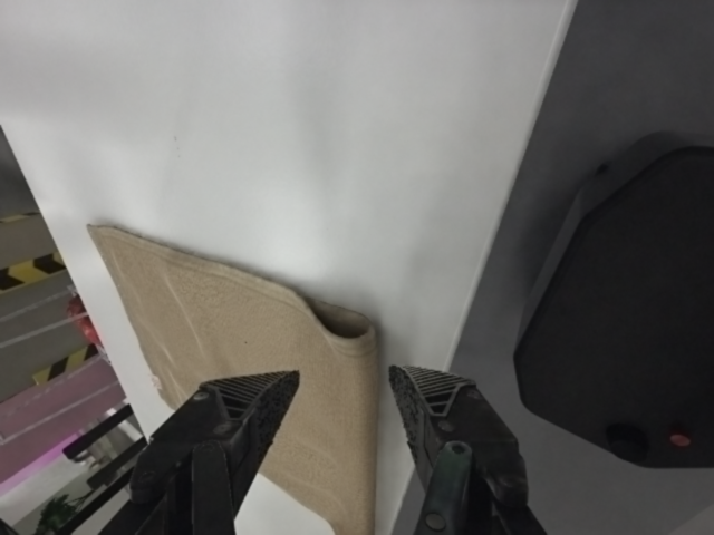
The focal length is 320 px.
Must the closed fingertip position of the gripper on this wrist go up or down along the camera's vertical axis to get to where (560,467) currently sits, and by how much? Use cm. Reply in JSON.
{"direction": "down", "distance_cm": 66.2}

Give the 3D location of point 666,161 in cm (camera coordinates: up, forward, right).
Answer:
(15.2, 45.6, 44.0)

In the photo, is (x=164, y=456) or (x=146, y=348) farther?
(x=146, y=348)

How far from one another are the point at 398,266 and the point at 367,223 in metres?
0.031

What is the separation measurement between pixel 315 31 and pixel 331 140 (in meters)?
0.050

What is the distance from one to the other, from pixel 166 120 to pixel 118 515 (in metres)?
0.251

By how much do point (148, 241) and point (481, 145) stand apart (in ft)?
1.054

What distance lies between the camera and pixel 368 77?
5.96 inches

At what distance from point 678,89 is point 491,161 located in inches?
31.75

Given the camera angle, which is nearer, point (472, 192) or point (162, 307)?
point (472, 192)

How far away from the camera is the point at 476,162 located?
143mm

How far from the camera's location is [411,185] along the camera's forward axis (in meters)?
0.163

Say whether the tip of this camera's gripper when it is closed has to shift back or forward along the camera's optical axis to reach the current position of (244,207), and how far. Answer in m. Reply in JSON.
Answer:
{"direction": "forward", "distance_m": 0.060}

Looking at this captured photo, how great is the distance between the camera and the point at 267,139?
198 mm

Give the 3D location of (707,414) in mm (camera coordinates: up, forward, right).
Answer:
(-257, 562, 615)

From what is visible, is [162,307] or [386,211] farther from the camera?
[162,307]

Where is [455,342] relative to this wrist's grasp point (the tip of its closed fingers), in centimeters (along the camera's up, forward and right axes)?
(1.0, 1.6, 6.6)

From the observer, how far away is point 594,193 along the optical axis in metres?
0.591

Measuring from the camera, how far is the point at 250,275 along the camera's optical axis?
0.255 m

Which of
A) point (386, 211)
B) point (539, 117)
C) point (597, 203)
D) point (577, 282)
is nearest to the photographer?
point (386, 211)

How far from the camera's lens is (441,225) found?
16.4 cm

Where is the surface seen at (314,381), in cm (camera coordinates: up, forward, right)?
(-9.2, 25.9, -3.5)

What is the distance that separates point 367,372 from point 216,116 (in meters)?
0.195

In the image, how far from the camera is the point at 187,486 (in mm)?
89

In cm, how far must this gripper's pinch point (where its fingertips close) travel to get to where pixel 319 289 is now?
7.1

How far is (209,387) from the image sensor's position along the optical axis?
12.3 cm

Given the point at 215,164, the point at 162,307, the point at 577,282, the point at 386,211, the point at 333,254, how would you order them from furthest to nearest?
the point at 577,282, the point at 162,307, the point at 215,164, the point at 333,254, the point at 386,211
